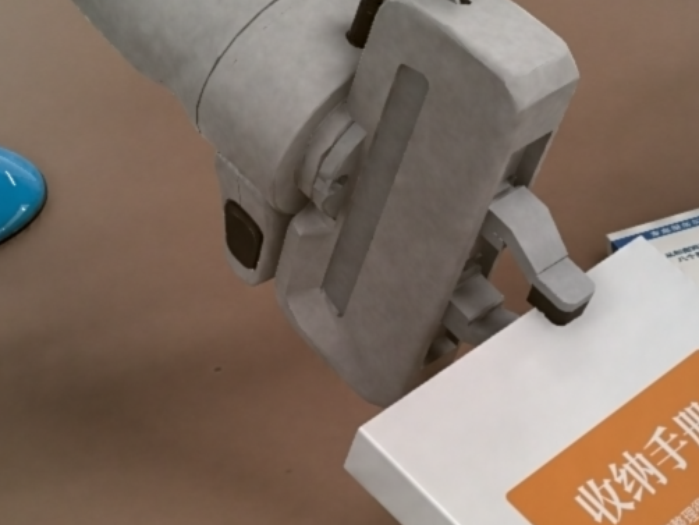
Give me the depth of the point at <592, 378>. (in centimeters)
82.4
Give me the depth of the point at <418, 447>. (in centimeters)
78.4
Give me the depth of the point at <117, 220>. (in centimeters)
129.2
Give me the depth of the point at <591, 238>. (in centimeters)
121.5
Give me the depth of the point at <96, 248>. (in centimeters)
126.6
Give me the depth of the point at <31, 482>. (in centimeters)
107.1
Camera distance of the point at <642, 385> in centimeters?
82.8
